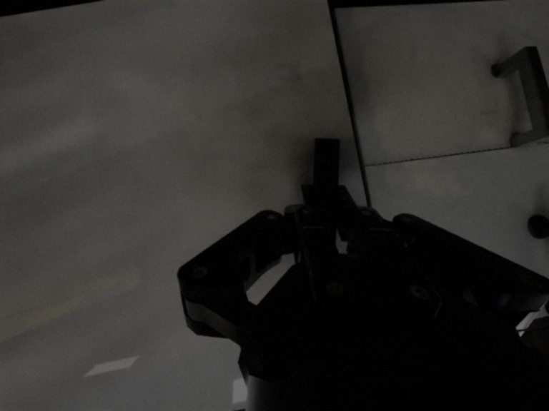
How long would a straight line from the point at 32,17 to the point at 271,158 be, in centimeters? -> 23.4
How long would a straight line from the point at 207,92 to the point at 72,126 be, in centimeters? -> 11.1
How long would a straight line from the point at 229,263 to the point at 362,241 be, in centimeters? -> 6.1
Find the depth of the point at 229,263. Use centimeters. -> 9.1
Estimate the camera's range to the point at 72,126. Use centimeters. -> 19.7
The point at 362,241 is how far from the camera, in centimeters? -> 11.4
